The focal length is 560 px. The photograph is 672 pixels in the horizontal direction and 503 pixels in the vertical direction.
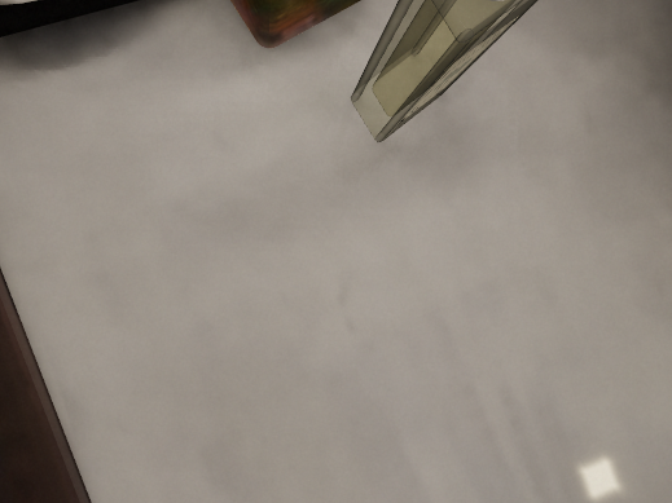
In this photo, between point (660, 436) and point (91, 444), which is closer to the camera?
point (91, 444)

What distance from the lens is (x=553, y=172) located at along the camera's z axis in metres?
0.202

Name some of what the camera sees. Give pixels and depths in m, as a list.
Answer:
- clear tall perfume bottle [443, 4]: 0.111 m

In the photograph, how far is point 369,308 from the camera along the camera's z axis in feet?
0.628

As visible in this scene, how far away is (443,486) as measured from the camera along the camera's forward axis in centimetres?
19.1

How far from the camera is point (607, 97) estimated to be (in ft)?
0.678

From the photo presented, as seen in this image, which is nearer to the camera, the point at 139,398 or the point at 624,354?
the point at 139,398

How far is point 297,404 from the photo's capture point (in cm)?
18.7

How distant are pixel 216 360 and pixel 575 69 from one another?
0.167m

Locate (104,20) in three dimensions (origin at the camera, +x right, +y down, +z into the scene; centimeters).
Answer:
(-7.7, -7.7, 18.7)

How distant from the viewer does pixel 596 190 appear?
0.669ft

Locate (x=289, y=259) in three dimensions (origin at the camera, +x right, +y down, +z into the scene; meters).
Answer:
(-0.016, 0.003, 0.189)

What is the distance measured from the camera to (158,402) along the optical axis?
0.182 meters

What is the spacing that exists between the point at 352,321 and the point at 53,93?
0.124 m

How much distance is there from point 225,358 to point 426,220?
0.273ft

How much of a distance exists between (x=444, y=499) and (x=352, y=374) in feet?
0.176

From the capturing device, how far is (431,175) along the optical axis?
0.197 meters
